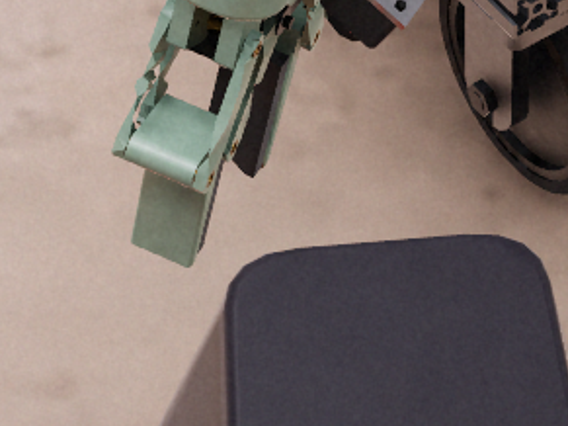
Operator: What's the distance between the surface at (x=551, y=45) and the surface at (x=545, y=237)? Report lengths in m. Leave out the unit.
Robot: 0.14
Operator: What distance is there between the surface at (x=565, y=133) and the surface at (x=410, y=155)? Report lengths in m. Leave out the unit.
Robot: 0.13
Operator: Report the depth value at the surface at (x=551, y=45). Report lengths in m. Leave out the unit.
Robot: 2.11
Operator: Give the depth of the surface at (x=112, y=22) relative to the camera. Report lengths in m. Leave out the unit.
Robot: 2.33
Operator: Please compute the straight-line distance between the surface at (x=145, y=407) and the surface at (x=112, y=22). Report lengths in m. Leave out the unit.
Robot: 0.30
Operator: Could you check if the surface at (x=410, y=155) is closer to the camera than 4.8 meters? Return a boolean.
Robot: true
